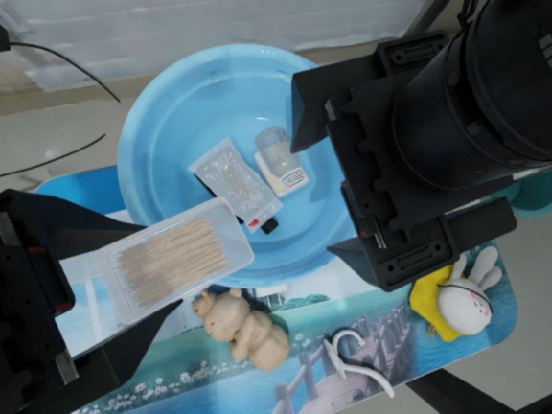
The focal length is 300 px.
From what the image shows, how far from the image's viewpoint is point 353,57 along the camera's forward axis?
100.1 centimetres

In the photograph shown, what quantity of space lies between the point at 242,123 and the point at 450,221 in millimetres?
311

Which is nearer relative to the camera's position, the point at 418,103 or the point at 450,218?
the point at 418,103

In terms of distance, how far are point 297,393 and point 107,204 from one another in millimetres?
326

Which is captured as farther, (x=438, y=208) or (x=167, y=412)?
(x=167, y=412)

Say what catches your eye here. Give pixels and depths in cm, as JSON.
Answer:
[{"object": "white hook", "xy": [332, 352], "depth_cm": 35.0}, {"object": "clear toothpick box", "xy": [146, 270], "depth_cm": 21.2}, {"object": "tan bear", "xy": [232, 321], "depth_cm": 32.9}, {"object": "white bunny plush", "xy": [458, 306], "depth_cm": 34.5}, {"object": "clear plastic bottle", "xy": [279, 149], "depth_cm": 34.9}]

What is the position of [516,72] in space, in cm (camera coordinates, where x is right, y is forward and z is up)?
(6.1, 6.7, 3.4)

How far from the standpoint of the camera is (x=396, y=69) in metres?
0.165

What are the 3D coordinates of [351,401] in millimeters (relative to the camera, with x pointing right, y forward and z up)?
(96, 360, -242)

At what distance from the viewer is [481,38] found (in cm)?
7.6

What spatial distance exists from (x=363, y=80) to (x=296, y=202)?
0.242 meters

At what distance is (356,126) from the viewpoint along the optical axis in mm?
143

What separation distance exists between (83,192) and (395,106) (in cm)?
38.6

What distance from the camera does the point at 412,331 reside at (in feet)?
1.238

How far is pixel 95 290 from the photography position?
0.371 m

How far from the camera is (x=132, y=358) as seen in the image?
0.158 metres

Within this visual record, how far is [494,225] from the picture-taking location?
0.161m

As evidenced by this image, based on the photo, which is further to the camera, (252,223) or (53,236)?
(252,223)
